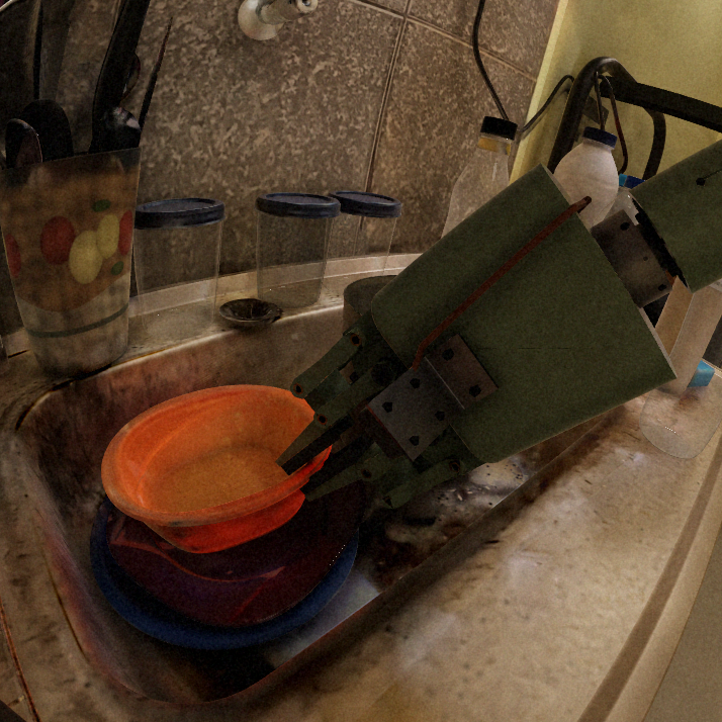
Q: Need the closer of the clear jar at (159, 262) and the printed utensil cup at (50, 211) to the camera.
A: the printed utensil cup
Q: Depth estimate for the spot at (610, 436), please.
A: 326 mm
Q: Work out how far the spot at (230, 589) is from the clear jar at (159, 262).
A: 250 mm
